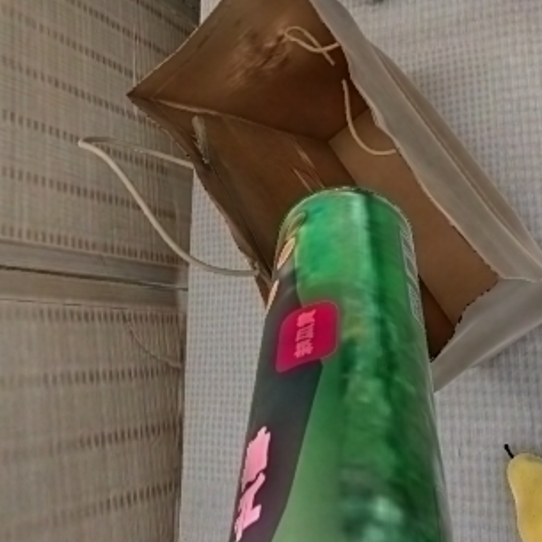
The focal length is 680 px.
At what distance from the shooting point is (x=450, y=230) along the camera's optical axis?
0.64m

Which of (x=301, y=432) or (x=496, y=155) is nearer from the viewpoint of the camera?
(x=301, y=432)

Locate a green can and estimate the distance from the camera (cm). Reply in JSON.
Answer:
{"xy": [329, 487], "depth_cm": 18.1}

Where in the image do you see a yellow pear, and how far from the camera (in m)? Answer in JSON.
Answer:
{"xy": [541, 487], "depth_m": 0.530}

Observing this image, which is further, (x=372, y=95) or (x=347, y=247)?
(x=372, y=95)

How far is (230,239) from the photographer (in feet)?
2.53

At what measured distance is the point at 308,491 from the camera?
0.595ft

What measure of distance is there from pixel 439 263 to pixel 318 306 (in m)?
0.43

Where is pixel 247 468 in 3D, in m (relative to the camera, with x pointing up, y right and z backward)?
(-0.056, -0.006, -0.206)

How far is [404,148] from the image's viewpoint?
401 millimetres

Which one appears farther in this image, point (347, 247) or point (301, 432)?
point (347, 247)

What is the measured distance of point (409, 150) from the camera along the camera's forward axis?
1.352 ft

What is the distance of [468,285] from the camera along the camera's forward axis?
0.63 m

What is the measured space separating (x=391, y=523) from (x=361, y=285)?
0.09 metres

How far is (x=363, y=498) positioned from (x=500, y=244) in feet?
0.91

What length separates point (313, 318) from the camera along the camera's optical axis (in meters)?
0.23

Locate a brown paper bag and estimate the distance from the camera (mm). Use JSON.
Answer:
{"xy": [278, 109], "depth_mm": 614}

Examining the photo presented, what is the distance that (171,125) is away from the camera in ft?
1.61

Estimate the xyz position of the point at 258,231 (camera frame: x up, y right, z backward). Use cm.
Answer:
(2.7, -0.8, -46.2)

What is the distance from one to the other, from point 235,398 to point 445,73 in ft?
1.33
